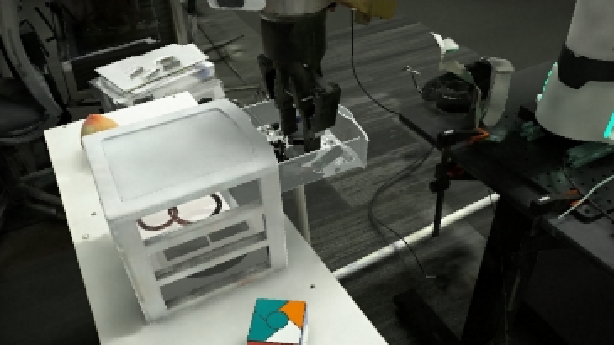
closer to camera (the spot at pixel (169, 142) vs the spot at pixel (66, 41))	The spot at pixel (169, 142).
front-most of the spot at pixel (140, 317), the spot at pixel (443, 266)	The spot at pixel (140, 317).
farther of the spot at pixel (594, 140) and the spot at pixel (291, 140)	The spot at pixel (594, 140).
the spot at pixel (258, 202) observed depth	59.4 cm.
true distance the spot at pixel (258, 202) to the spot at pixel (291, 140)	14.2 cm.
